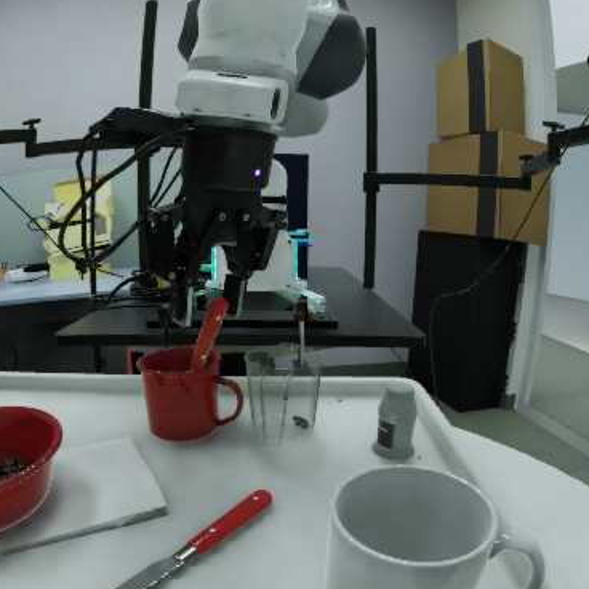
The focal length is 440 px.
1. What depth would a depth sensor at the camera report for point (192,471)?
Maybe 14.7 in.
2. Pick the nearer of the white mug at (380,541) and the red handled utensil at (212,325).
That would be the white mug.
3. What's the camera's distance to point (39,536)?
It's roughly 10.1 in from the lens.
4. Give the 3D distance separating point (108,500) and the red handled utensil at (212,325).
The distance is about 7.0 in.
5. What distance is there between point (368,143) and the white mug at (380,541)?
The distance is about 39.0 in.
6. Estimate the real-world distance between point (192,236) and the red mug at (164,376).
Looks like 5.7 in.
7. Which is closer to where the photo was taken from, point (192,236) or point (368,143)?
Pretty sure it's point (192,236).
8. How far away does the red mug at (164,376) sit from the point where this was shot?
The red mug at (164,376) sits about 16.2 in away.
